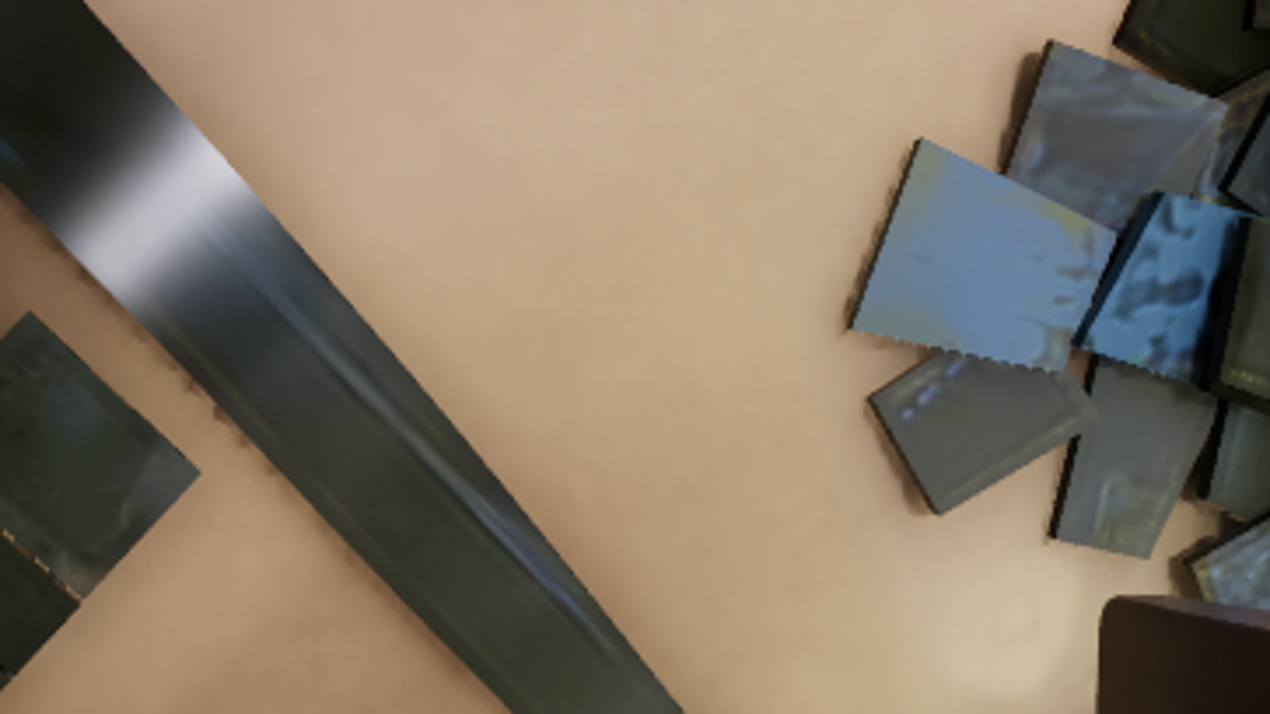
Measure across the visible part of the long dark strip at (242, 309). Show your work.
True span: about 2.0 cm
Opposite edges: (183, 367), (304, 250)
Apparent span = sqrt((304 - 183)^2 + (367 - 250)^2) = 168 px
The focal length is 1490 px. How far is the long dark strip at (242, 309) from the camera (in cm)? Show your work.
Depth = focal length * true span / apparent span = 1490 * 2.0 / 168 = 17.7 cm
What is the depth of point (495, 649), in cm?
19.2
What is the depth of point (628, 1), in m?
0.20
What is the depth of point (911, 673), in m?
0.21
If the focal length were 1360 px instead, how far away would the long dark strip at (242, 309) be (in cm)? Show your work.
Depth = focal length * true span / apparent span = 1360 * 2.0 / 168 = 16.2 cm
